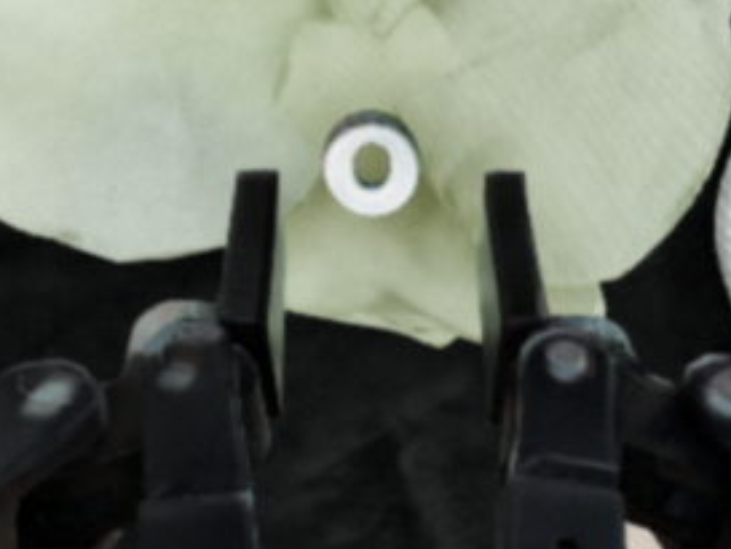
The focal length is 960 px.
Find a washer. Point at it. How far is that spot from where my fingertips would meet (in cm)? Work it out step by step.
Where the fingertips would meet: pixel (378, 213), depth ≈ 16.7 cm
Washer: pixel (405, 186), depth ≈ 19.7 cm
Ahead = object depth − fingertip depth = 19.7 − 16.7 = 3.0 cm
Right of the fingertips ≈ 0.6 cm
Down from the fingertips ≈ -0.4 cm
Distance = √(ahead² + right² + down²) = √(3.0² + 0.6² + (-0.4)²) = 3.1 cm
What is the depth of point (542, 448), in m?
0.111
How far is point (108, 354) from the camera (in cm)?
26.1
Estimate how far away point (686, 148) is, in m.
0.191
